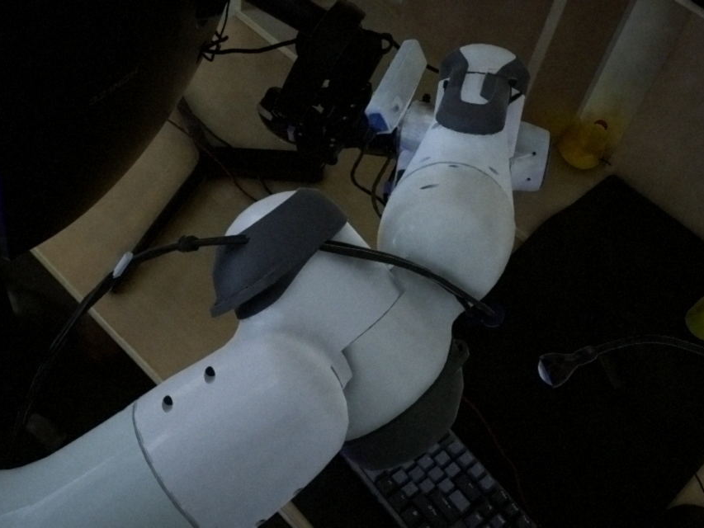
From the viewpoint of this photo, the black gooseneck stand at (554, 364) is 29.0 inches away.
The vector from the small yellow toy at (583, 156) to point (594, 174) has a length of 1.9 inches.
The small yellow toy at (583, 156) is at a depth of 54.1 inches.
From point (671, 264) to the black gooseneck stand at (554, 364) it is 25.6 inches.
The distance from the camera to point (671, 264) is 50.9 inches.
